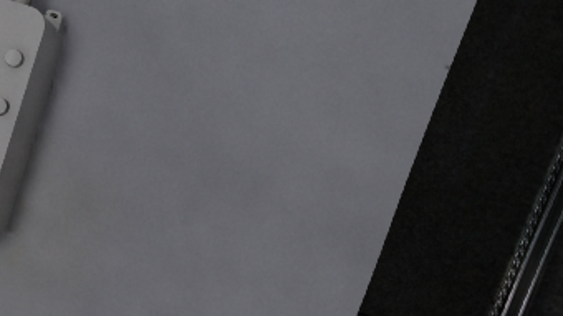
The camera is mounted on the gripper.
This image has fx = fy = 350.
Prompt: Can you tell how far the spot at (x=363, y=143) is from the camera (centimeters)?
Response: approx. 34.5 cm

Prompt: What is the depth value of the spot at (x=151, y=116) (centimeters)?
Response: approx. 31.8 cm

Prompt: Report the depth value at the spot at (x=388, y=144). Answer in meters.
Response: approx. 0.348 m

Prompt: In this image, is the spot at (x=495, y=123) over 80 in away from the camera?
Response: no

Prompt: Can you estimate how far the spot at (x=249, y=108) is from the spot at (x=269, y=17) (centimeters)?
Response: approx. 8.6 cm

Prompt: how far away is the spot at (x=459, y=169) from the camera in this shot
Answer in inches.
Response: approx. 42.6 in

